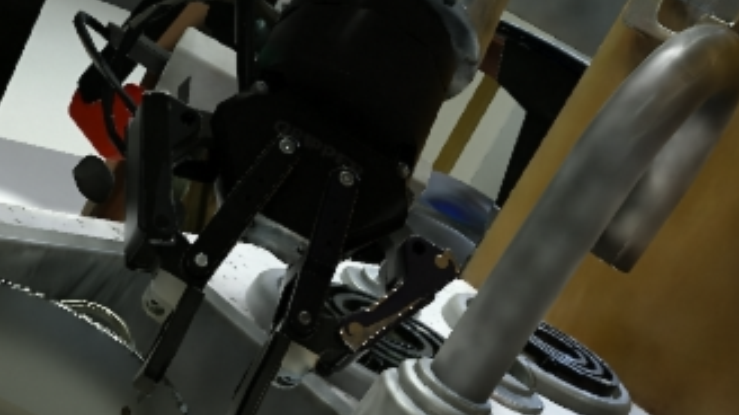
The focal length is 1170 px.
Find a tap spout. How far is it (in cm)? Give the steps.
Pixel: (692, 107)
Endpoints: (473, 403), (724, 27)
Span in the image = √((724 - 473)² + (403 - 27)²) = 452 px
Actual span ≈ 12.1 cm
Depth = focal length × actual span / span in the image = 1170 × 12.1 / 452 = 31.3 cm
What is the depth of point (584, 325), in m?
0.808
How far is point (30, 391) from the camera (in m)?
0.468
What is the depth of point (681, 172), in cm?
36.9
